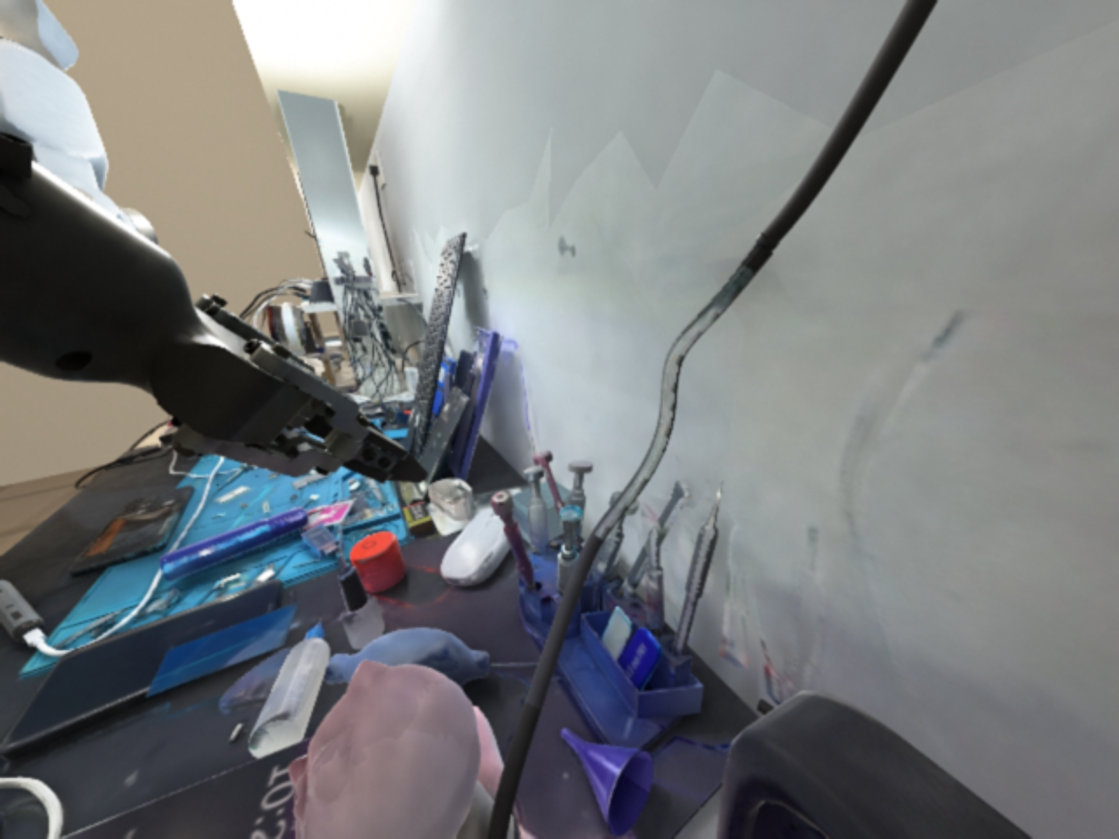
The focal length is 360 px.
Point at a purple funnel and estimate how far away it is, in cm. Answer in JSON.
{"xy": [611, 769], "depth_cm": 19.3}
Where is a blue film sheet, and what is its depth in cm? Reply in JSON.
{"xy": [193, 656], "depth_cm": 28.4}
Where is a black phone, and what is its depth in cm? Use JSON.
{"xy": [116, 679], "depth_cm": 27.4}
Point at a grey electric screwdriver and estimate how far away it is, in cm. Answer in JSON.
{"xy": [21, 623], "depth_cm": 31.9}
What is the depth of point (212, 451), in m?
0.111
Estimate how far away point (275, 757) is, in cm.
20.9
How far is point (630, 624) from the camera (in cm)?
25.5
